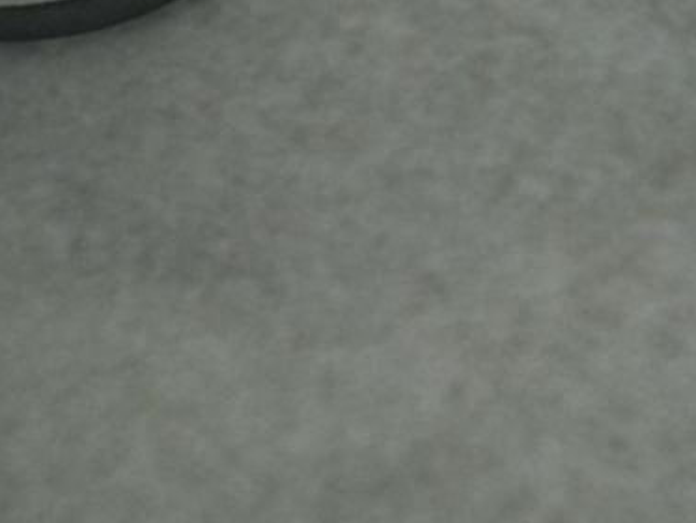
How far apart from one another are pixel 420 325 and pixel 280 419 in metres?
0.028

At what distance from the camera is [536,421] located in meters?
0.231

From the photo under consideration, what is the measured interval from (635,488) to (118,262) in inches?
3.76

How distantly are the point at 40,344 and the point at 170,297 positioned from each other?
23 mm

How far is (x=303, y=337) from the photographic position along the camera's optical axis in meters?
0.243

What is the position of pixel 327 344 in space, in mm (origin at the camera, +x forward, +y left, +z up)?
(242, 3, -14)

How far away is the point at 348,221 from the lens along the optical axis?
0.839 ft

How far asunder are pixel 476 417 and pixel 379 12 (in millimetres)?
90

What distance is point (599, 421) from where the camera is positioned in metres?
0.230

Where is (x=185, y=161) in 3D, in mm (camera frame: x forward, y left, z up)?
(266, 29, 18)

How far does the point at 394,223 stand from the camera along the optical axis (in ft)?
0.835

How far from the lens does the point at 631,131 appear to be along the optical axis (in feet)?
0.858

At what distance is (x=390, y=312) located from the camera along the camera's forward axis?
0.244 metres

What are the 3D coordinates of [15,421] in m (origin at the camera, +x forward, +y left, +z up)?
(0.239, 0.054, -0.026)

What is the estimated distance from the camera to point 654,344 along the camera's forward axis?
0.776 feet

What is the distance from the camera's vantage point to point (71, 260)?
10.08 inches

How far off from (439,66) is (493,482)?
3.37 inches
